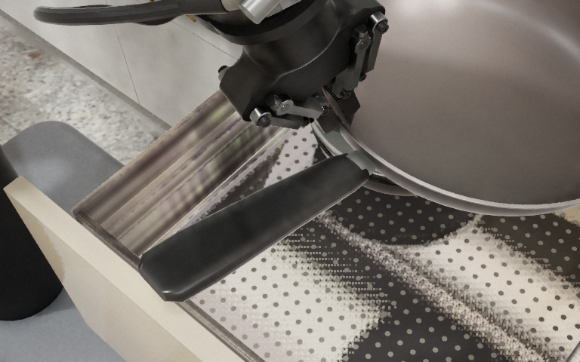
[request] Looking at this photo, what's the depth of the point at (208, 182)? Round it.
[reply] 80 centimetres
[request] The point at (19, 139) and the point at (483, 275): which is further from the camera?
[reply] the point at (19, 139)
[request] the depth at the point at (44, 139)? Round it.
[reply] 118 centimetres
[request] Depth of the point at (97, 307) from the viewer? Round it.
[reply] 69 centimetres
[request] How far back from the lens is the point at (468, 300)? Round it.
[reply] 73 centimetres
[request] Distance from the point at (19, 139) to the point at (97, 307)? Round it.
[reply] 58 centimetres
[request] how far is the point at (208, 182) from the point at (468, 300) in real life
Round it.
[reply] 30 centimetres
